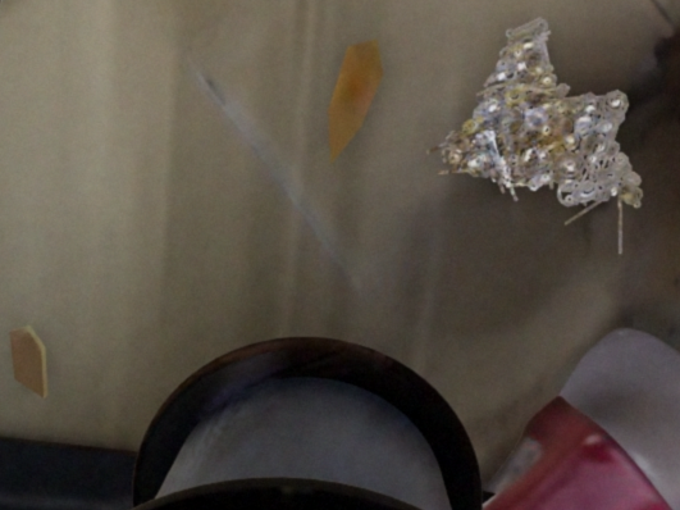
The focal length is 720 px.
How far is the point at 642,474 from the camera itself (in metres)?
0.172

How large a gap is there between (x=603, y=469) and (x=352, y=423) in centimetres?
8.7

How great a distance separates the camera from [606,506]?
16.7cm

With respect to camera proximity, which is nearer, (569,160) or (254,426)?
(254,426)

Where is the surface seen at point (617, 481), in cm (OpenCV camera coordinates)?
(6.7, 5.4, 16.8)

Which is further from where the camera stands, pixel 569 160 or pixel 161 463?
pixel 569 160

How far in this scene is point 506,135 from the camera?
8.73 inches

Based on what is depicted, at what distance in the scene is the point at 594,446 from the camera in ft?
0.578

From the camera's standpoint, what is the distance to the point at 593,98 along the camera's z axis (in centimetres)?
21.9

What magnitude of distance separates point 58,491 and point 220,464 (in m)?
0.173

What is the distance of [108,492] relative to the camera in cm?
24.5

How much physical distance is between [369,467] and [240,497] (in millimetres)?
31

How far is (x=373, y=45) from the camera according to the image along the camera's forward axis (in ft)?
0.716

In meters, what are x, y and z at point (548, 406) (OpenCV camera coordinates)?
(0.063, 0.046, 0.212)

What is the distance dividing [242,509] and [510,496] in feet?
0.432

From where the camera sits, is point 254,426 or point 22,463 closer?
point 254,426

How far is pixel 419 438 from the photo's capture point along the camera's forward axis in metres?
0.129
